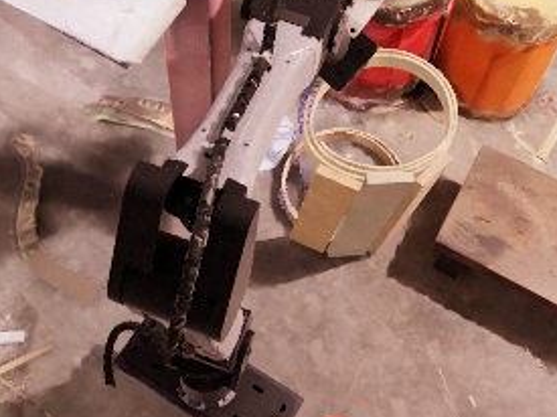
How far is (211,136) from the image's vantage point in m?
0.594

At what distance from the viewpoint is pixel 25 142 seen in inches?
47.47

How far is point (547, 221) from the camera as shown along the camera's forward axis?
109.9 centimetres

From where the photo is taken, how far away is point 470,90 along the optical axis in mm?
1226

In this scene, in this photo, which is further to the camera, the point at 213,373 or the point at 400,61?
the point at 400,61

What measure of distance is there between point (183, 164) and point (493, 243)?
614 mm

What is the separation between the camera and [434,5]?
1068mm

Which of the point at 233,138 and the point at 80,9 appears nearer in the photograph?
the point at 233,138

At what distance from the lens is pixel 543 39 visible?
1090 mm

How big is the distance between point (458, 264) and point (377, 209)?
0.191 meters

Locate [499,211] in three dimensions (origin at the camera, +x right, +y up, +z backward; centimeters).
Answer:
(29.1, -0.3, -110.2)

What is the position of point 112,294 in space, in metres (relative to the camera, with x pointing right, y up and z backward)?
(-0.121, -0.062, -0.610)

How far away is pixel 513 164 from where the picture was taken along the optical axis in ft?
3.723

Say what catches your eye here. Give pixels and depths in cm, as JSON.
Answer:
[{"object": "orange cylinder", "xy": [487, 81], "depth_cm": 119.6}]

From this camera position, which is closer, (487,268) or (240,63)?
(240,63)

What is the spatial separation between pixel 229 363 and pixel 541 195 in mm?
518

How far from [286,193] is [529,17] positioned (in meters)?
0.404

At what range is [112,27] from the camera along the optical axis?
2.110 feet
